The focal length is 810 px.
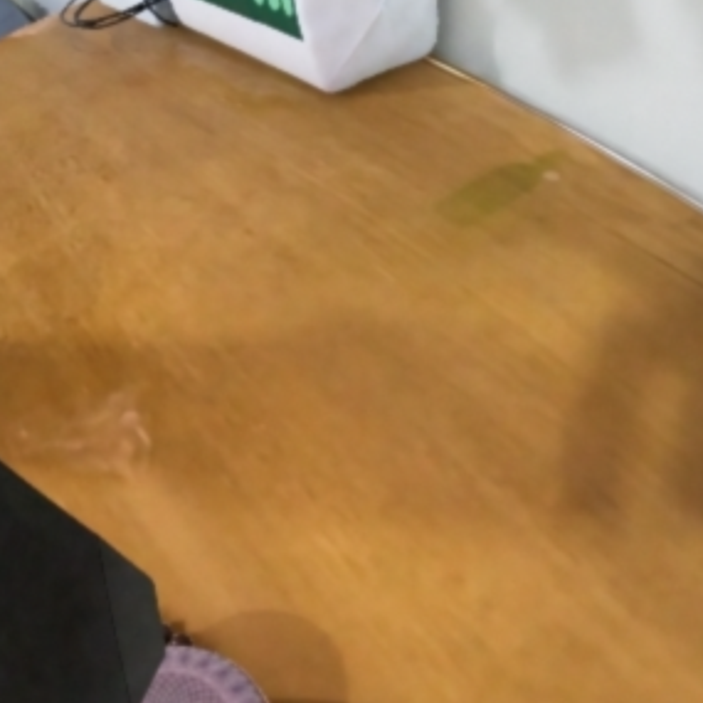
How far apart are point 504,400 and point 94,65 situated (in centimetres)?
48.6

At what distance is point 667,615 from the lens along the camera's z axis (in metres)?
0.260

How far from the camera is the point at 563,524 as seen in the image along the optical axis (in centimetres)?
29.2

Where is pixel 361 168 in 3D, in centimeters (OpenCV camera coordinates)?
(0.5, -10.7, 46.7)

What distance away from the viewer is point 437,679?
0.844 feet

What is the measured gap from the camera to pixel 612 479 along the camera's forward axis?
0.302m

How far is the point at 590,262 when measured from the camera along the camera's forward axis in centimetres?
38.9

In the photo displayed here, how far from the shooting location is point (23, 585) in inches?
2.70

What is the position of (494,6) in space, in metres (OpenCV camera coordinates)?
(0.090, -0.232, 0.499)

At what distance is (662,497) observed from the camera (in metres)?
0.293

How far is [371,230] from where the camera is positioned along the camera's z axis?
426 mm

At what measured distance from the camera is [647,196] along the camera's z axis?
1.385 feet

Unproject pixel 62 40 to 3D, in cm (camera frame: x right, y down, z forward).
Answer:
(-27.4, -28.9, 68.7)
